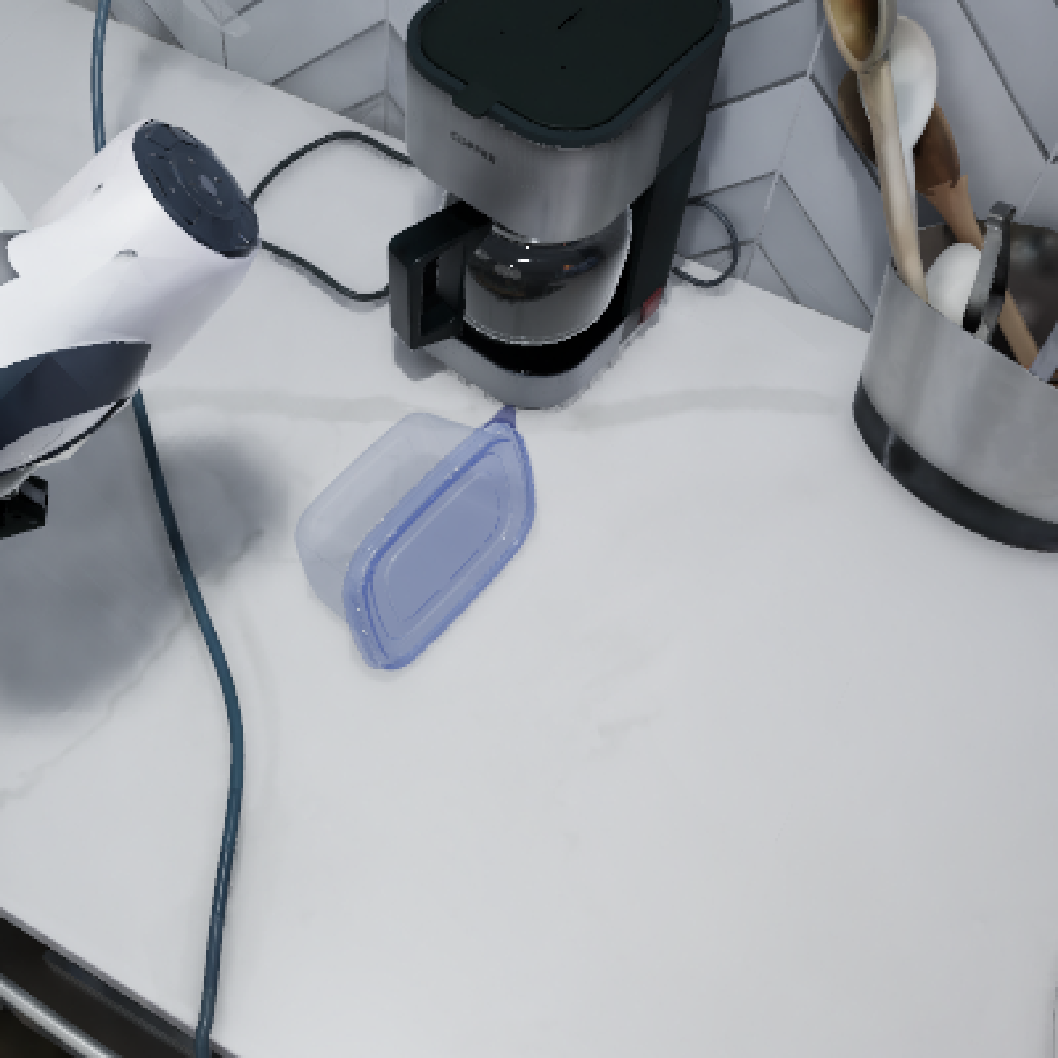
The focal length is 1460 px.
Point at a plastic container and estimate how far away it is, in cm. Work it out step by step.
Pixel: (448, 506)
Endpoints: (351, 635), (531, 456)
Size in the image = sqrt((531 - 351)^2 + (635 - 456)^2) = 254 px
True size: about 15.8 cm
Distance = focal length * true size / size in the image = 1460 * 15.8 / 254 = 90.8 cm
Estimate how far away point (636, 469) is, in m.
0.97
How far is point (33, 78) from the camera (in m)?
1.17
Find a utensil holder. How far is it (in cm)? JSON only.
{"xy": [987, 469], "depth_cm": 89.3}
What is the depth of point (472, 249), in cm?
90.5
